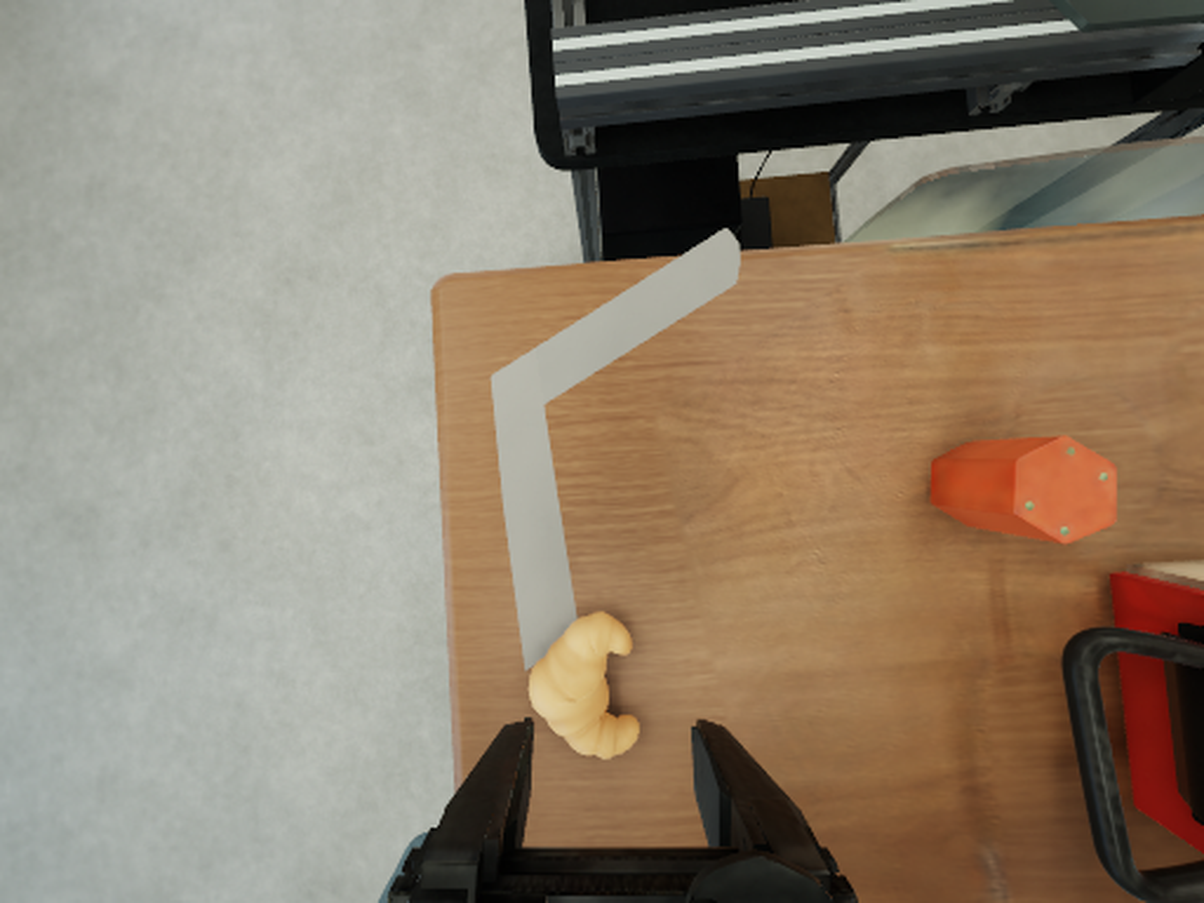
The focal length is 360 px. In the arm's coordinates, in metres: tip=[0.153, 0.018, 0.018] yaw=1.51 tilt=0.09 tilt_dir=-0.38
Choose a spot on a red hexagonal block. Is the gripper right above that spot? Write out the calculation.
Red hexagonal block: pixel (1082, 495)
Spot straight below the gripper: (613, 655)
Gap right in the image ≈ 0.187 m
Gap up in the image ≈ 0.087 m
Image right, in the arm's axes = (cos(yaw), sin(yaw)) = (cos(1.51), sin(1.51)) = (0.061, 0.998)
Image up, in the arm's axes = (-sin(yaw), cos(yaw)) = (-0.998, 0.061)
Move = gap right × image right + gap up × image up = 0.187 × (0.061, 0.998) + 0.087 × (-0.998, 0.061) = (-0.075, 0.192) m
Target = tip + move = (0.153, 0.018) + (-0.075, 0.192) = (0.078, 0.210) m
Length of the move = √((-0.075)² + 0.192²) = 0.206 m
Lined up (within 0.02 m)? 0.206 ≥ 0.02, so no
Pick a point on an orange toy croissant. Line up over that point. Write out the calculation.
Orange toy croissant: pixel (582, 692)
Spot straight below the gripper: (613, 655)
Gap right in the image ≈ -0.015 m
Gap up in the image ≈ -0.005 m
Image right, in the arm's axes = (cos(yaw), sin(yaw)) = (cos(1.51), sin(1.51)) = (0.061, 0.998)
Image up, in the arm's axes = (-sin(yaw), cos(yaw)) = (-0.998, 0.061)
Move = gap right × image right + gap up × image up = -0.015 × (0.061, 0.998) + (-0.005) × (-0.998, 0.061) = (0.004, -0.015) m
Target = tip + move = (0.153, 0.018) + (0.004, -0.015) = (0.157, 0.003) m
Length of the move = √(0.004² + (-0.015)²) = 0.016 m
Lined up already (within 0.02 m)? 0.016 < 0.02, so yes
